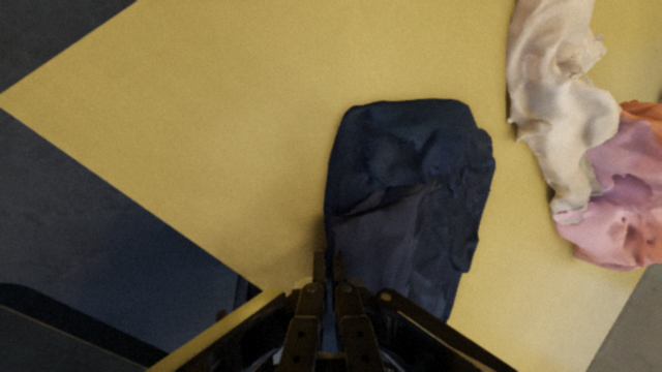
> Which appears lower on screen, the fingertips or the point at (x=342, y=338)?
the point at (x=342, y=338)
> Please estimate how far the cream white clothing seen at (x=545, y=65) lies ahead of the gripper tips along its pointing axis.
0.098 metres
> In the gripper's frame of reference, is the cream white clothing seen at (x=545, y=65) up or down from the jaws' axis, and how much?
up 0.168 metres
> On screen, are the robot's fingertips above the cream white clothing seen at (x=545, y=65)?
no
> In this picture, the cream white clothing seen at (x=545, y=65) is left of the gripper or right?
right
